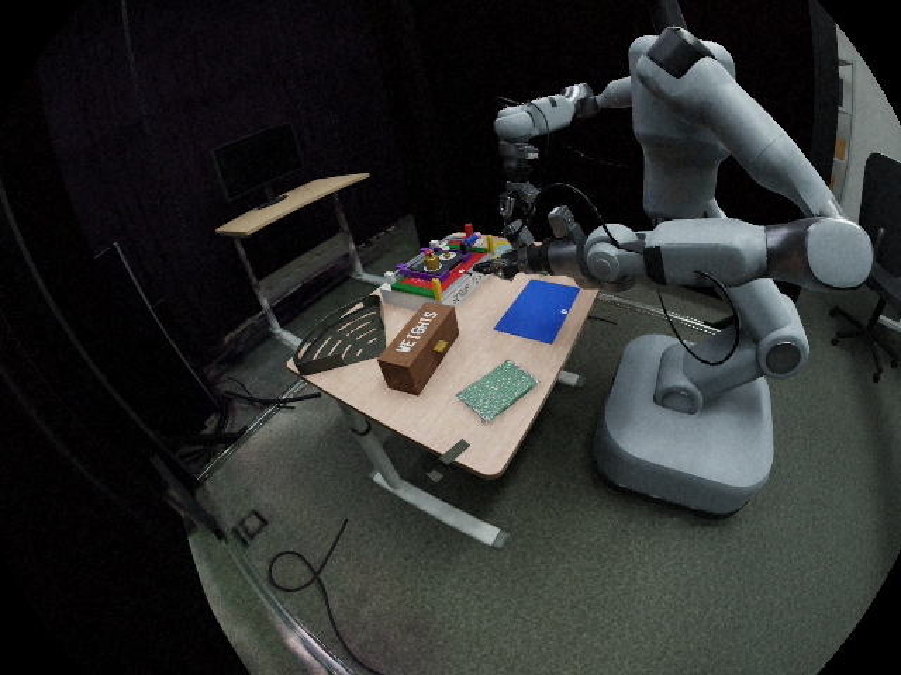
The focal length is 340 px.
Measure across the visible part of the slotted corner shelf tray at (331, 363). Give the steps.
Physical size ≈ 22.4 cm
Opposite edges: (298, 346), (384, 323)
Size in pixels = √((384 - 298)² + (346 - 323)²) = 89 px
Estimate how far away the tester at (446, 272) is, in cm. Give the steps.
Physical size ≈ 32.2 cm
Opposite edges: (399, 306), (492, 240)
Size in pixels = √((492 - 399)² + (306 - 240)²) = 114 px
Distance from the camera = focal length · physical size / size in pixels = 340 · 32.2 / 114 = 96.0 cm
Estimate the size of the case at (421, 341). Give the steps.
Physical size ≈ 21.0 cm
Opposite edges: (390, 388), (446, 305)
Size in pixels = √((446 - 390)² + (388 - 305)²) = 100 px
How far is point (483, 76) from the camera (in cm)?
144.6
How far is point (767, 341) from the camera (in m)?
0.56
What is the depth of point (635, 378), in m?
0.96
